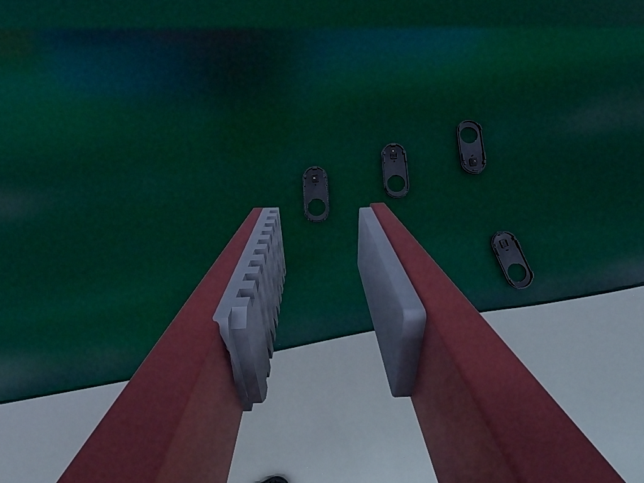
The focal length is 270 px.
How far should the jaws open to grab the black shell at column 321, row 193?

about 1.4 centimetres

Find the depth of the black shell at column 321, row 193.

about 15.5 centimetres

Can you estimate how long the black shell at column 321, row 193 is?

about 3.2 centimetres

